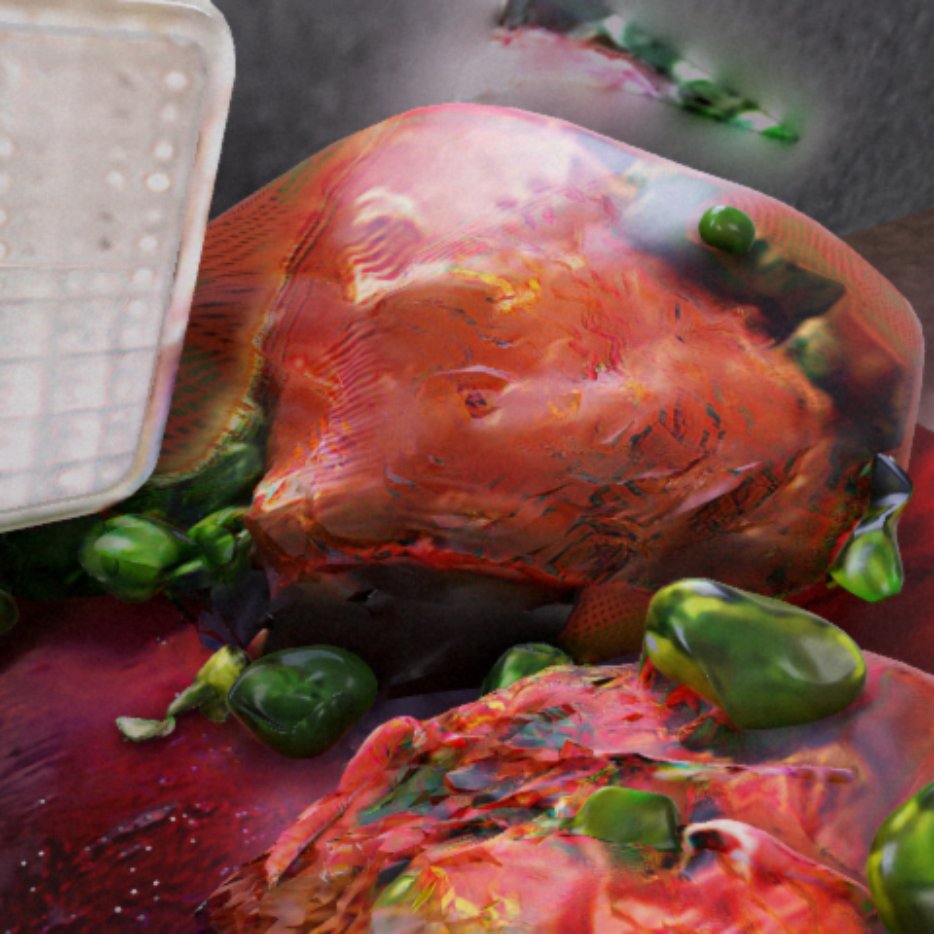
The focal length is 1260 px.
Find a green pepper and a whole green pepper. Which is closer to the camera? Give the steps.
Green pepper: at (312, 682), depth ≈ 84.4 cm
Whole green pepper: at (734, 226), depth ≈ 110.6 cm
Compare the depths: 84.4 < 110.6
Closer to the camera: green pepper
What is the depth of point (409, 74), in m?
1.66
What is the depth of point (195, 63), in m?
0.66
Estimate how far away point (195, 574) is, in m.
0.95
